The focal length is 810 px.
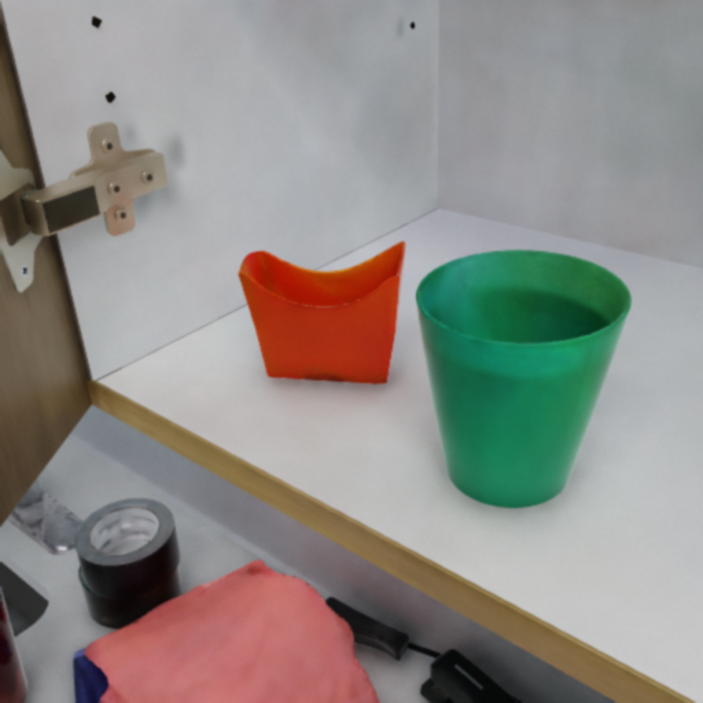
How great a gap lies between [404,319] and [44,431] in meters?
0.203

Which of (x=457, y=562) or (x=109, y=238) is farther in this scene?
(x=109, y=238)

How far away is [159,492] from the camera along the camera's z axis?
1.147 meters

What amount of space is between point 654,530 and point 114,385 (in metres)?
0.266

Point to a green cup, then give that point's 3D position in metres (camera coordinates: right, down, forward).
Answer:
(508, 382), at (0.054, 0.011, 0.279)

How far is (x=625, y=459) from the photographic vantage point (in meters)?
0.345

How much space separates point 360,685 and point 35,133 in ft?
2.023

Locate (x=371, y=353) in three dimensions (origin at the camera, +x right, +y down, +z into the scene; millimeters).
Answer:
(10, 1, 392)

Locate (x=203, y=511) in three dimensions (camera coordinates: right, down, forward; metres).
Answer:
(-0.200, 0.217, 1.095)

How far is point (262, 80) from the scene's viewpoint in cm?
45.0

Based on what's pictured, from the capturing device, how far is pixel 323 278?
1.301 feet

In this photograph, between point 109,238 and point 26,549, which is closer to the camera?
point 109,238

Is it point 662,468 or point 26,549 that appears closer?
point 662,468

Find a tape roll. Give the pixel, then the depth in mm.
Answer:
(129, 525), 978 mm

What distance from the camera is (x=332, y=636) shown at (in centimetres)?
81.8

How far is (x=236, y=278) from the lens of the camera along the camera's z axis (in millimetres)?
479

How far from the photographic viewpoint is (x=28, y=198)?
0.347m

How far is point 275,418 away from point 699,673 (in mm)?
208

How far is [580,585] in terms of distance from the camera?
0.934ft
